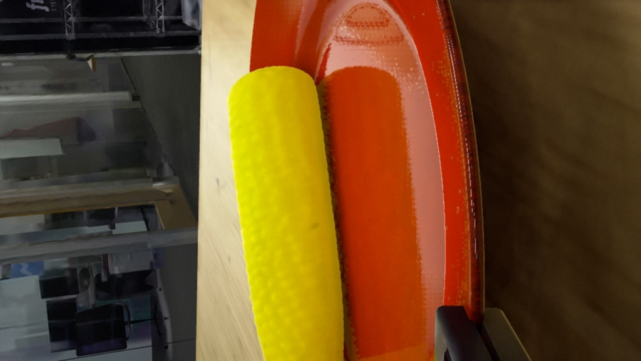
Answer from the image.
i need the depth for the yellow corn located at 261,165
=> 304 mm.
i need the depth for the spot at 615,143
=> 176 mm.
i need the depth for the spot at 468,294
=> 157 mm.
i need the depth for the spot at 348,37
=> 288 mm.
i need the depth for the spot at 513,177
=> 216 mm.
i need the depth for the spot at 558,36
=> 193 mm.
